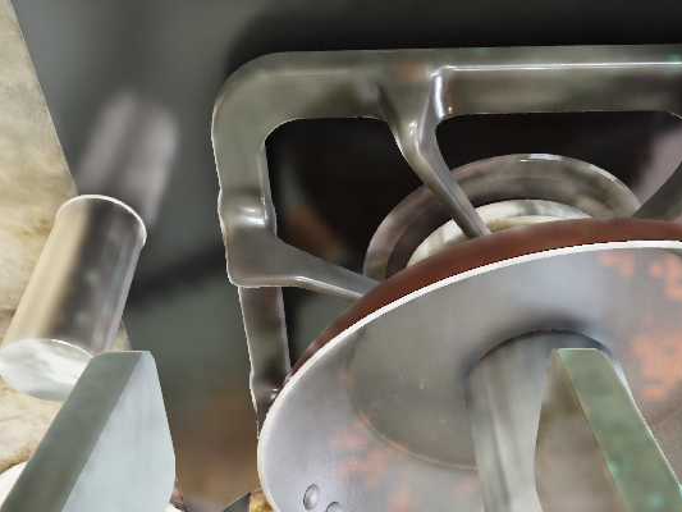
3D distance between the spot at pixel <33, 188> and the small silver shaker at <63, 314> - 70 millimeters.
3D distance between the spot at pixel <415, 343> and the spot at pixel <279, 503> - 75 millimeters.
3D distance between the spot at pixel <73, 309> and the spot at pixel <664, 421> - 233 millimeters.
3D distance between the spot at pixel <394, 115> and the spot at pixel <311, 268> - 64 millimeters.
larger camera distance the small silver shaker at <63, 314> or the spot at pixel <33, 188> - The spot at pixel <33, 188>.
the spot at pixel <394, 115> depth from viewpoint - 200 millimeters.
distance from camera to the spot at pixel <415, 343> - 250 millimeters.
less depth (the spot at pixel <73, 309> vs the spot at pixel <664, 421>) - The spot at pixel <73, 309>.
